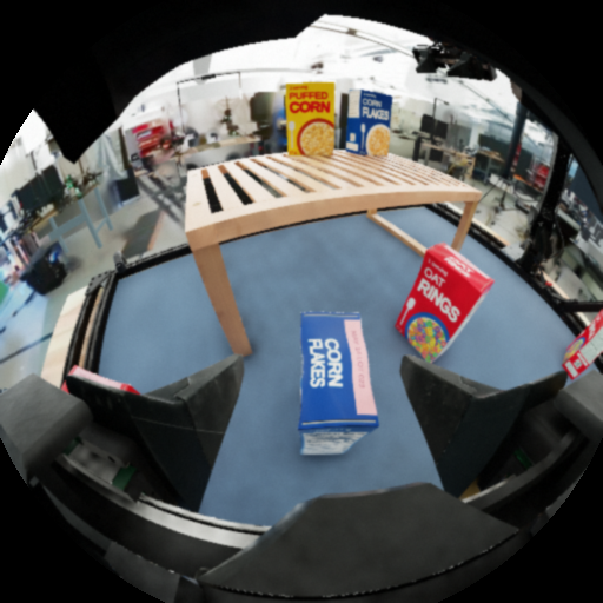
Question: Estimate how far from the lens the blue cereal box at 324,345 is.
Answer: 5.0 inches

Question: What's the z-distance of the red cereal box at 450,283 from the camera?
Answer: 7.4 inches

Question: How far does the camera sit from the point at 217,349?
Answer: 10.6 inches

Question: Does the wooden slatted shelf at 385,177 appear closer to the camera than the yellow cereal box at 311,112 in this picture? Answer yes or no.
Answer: Yes

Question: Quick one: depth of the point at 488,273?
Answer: 14.7 inches

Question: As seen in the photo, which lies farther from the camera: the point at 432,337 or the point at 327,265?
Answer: The point at 327,265

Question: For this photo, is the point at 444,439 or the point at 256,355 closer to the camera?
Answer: The point at 444,439

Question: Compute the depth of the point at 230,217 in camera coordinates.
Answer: 5.8 inches

